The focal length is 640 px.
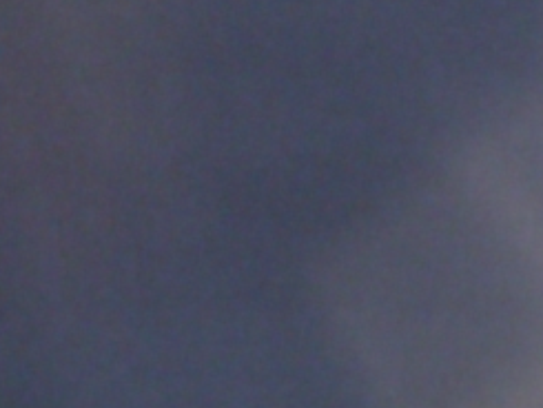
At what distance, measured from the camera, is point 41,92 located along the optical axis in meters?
0.03

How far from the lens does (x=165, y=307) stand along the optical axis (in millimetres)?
32

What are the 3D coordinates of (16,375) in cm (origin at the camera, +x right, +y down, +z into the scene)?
(-1.2, 0.8, 3.6)

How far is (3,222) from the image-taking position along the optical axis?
3.1cm

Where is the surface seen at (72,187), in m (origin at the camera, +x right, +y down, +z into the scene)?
(-0.008, -0.001, 0.030)

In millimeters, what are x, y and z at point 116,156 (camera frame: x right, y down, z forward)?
(-6, -2, 29)

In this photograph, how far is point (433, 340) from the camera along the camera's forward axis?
31 millimetres

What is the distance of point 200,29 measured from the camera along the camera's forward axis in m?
0.03

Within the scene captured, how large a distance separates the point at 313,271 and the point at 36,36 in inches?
0.60

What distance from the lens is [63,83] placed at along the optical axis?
0.03m

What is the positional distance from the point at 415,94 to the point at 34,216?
18 mm

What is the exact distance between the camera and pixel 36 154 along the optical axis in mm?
29

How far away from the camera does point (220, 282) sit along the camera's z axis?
3.1 centimetres

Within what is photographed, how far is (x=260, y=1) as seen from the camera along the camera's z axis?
24 mm

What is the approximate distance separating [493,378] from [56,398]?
22 millimetres
